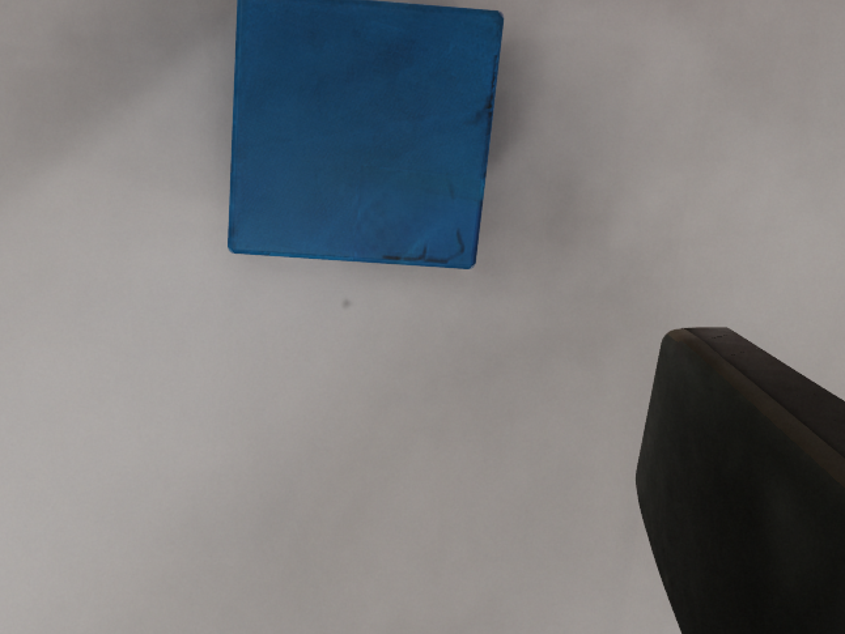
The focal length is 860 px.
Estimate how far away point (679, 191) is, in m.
0.219
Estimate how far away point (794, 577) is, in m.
0.064
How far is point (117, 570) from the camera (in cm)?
24.3
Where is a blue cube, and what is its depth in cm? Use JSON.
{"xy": [368, 165], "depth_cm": 16.5}
